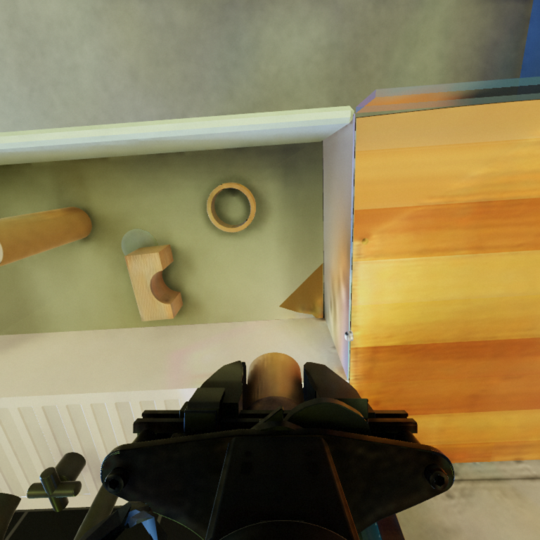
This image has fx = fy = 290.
From this vantage point, how far off is the wooden arch near (145, 261) (mm)? Leave out the unit.
237
Find out if the tall wooden cylinder near (48, 233) is farther than 500 mm from the camera
no
Please determine how far apart the tall wooden cylinder near (48, 233) and the surface at (296, 375) are. In mm, please. Leave out the unit.
200
